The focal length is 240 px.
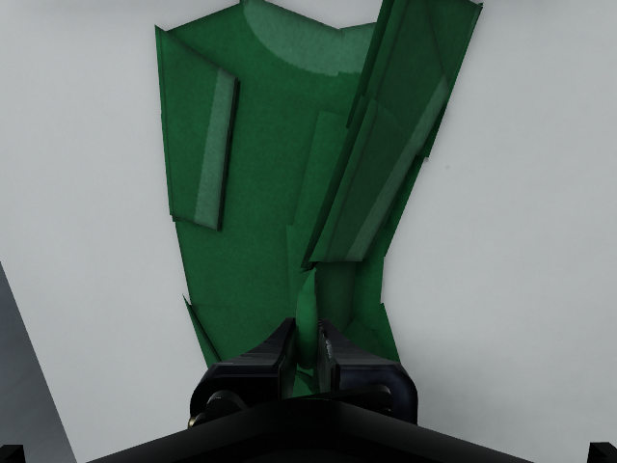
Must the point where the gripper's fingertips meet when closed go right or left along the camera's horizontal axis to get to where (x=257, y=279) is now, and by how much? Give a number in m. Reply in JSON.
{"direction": "left", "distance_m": 0.044}

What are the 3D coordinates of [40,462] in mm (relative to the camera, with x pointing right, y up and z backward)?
(-596, -514, -544)

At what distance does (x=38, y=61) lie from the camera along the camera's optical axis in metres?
0.205

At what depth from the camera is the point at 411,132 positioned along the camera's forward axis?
137mm

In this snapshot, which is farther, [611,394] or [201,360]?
[201,360]

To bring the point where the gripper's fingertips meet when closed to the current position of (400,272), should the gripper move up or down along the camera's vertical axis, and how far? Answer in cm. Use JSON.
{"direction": "up", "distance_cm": 2.9}

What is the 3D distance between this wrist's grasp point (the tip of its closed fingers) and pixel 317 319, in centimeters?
2.1

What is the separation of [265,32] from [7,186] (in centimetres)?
31.3

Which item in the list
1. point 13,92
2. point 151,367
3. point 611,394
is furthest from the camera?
point 151,367

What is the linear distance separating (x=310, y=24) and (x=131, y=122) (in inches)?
6.36

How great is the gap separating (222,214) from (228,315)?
3.97 inches

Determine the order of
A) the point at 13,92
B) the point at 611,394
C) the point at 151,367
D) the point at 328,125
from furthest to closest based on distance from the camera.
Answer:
the point at 151,367
the point at 13,92
the point at 611,394
the point at 328,125

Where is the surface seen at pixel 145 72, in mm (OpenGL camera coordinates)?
(-126, 122, -188)

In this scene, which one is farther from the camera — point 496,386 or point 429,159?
point 496,386

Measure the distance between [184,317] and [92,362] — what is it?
0.177 meters

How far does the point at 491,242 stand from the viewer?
173 millimetres

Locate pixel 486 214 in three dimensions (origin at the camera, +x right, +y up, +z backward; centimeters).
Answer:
(12.2, 1.2, -16.8)

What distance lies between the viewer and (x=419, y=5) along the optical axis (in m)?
0.105

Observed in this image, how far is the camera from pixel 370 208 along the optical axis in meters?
0.144

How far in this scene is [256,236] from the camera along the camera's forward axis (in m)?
0.204

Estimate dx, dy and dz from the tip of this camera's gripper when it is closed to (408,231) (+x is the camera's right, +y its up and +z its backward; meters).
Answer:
(0.075, 0.061, -0.043)

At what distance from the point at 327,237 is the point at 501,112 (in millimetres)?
134

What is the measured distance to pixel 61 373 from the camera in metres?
0.338

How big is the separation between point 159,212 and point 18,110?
0.158 metres

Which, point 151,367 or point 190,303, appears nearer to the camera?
point 190,303

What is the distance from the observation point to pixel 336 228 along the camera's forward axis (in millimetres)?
130

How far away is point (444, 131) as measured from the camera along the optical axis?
159 mm
